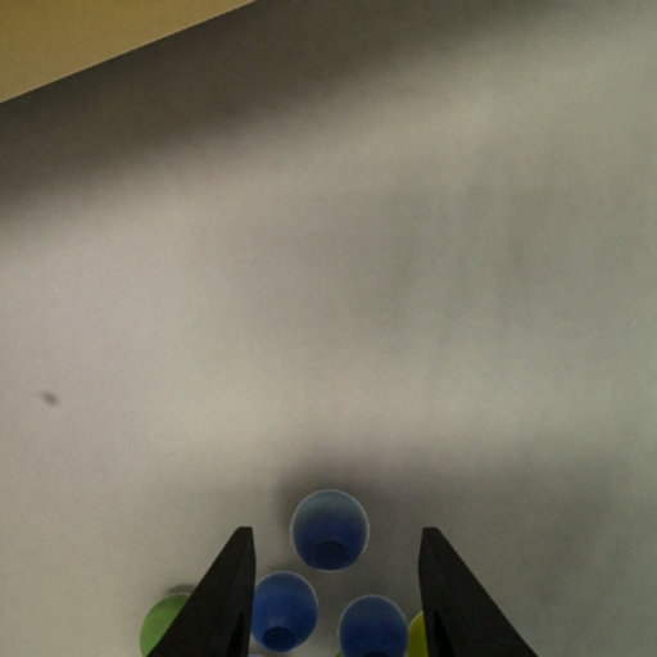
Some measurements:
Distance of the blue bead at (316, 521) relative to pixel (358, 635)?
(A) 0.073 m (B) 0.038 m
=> (B) 0.038 m
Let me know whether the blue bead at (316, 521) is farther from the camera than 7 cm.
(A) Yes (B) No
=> (A) Yes
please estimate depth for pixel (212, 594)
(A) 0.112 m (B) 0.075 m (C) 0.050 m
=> (B) 0.075 m
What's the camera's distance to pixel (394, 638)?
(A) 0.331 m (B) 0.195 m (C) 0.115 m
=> (C) 0.115 m
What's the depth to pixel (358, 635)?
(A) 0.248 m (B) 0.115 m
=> (B) 0.115 m
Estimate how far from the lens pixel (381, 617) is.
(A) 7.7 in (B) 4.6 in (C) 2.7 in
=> (B) 4.6 in
